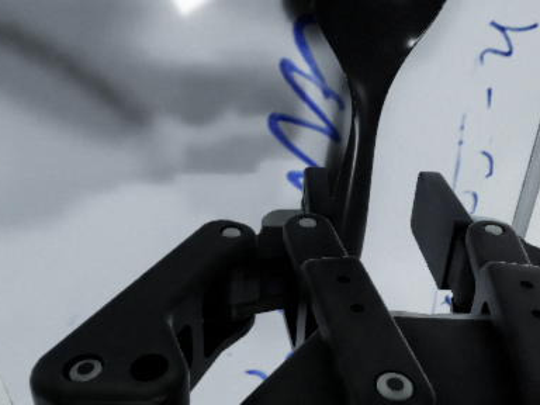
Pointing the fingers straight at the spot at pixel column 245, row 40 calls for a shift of 41 millimetres left and 46 millimetres up.
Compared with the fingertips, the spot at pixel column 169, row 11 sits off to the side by 63 millimetres left.
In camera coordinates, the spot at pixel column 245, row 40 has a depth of 170 millimetres.
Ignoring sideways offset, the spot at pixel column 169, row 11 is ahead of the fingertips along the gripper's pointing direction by 12 millimetres.
